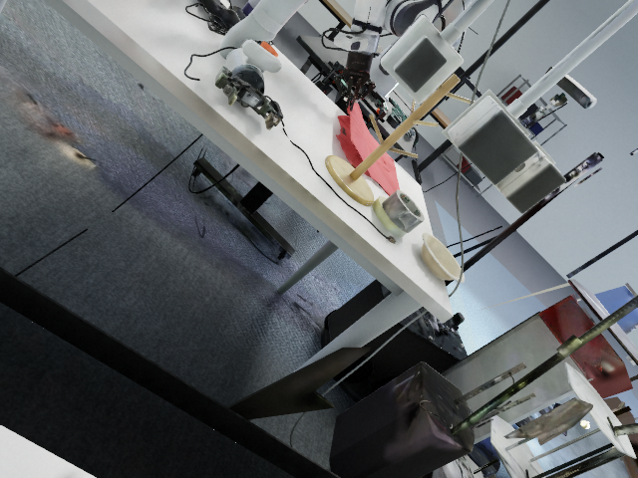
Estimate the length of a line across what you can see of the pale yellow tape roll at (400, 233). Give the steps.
Actual size ≈ 11.0 cm
Edge pixels: (376, 199), (398, 236)
Size in the image = √((398 - 376)² + (236 - 199)²) = 43 px
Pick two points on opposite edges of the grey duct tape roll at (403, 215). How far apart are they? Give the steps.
Actual size ≈ 10.0 cm
Edge pixels: (388, 197), (417, 225)
Size in the image = √((417 - 388)² + (225 - 197)²) = 40 px
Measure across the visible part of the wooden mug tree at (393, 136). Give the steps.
Actual size ≈ 35.6 cm
Edge pixels: (341, 189), (455, 75)
Size in the image = √((455 - 341)² + (189 - 75)²) = 161 px
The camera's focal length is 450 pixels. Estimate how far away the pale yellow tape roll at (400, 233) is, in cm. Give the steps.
Distance = focal length × actual size / size in the image = 450 × 11.0 / 43 = 115.1 cm
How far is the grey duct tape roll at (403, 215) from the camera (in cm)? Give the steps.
Distance = focal length × actual size / size in the image = 450 × 10.0 / 40 = 112.5 cm
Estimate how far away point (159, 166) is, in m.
1.93
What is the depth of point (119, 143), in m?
1.83
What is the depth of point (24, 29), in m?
1.88
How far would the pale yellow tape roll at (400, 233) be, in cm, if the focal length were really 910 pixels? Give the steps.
Distance = focal length × actual size / size in the image = 910 × 11.0 / 43 = 232.8 cm
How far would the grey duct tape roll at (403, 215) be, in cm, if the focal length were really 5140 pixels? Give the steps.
Distance = focal length × actual size / size in the image = 5140 × 10.0 / 40 = 1285.0 cm
